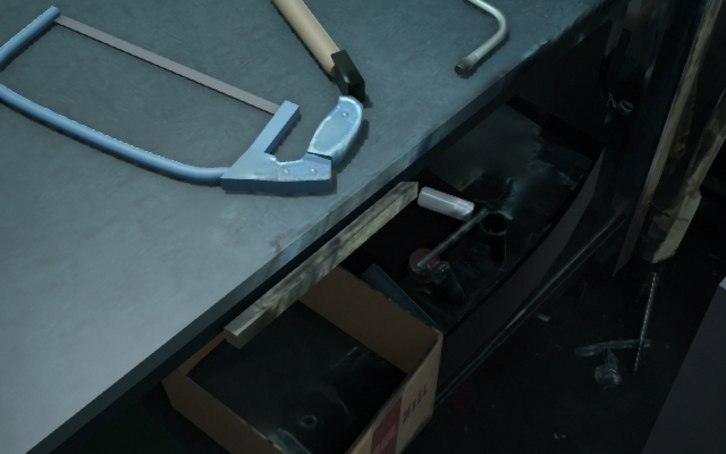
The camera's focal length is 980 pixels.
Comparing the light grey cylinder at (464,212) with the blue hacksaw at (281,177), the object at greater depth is the light grey cylinder.
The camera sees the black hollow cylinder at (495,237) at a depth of 1.42 metres.
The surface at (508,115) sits 1.67 metres from the camera.
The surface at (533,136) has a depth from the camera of 1.63 metres.
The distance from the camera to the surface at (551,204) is 1.54 metres.
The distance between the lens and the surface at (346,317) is 1.43 metres.
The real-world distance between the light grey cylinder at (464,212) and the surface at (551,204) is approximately 0.19 metres.
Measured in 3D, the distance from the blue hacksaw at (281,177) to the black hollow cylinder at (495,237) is 0.65 metres.
